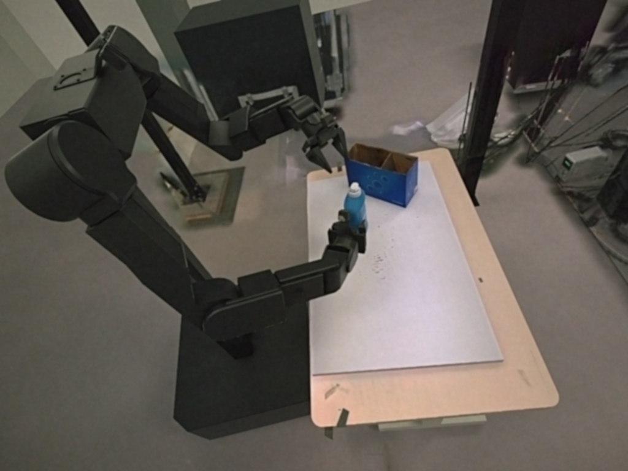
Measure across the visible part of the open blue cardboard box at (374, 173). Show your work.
Real size ≈ 26.9 cm
Edge pixels: (345, 166), (417, 183)
Size in the image = √((417 - 345)² + (183 - 166)²) = 74 px
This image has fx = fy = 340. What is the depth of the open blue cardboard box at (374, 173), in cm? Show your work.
Distance from the camera = focal length × real size / size in the image = 340 × 26.9 / 74 = 123.6 cm
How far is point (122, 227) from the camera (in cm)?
55.0
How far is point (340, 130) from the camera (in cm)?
88.8
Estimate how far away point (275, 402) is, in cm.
131.1
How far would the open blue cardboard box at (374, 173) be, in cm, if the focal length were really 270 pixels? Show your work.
Distance from the camera = focal length × real size / size in the image = 270 × 26.9 / 74 = 98.1 cm
